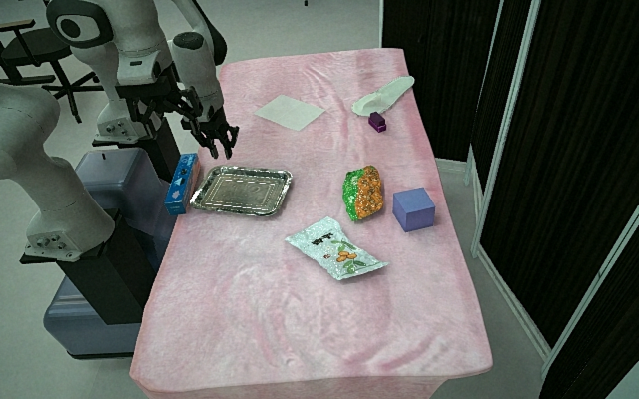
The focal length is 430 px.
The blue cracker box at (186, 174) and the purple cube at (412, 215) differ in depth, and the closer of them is the purple cube.
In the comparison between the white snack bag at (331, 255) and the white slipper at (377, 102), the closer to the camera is the white snack bag.
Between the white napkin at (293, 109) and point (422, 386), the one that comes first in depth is point (422, 386).
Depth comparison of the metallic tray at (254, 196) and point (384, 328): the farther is the metallic tray at (254, 196).
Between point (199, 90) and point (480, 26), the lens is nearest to point (199, 90).
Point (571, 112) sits 1119 millimetres from the camera.
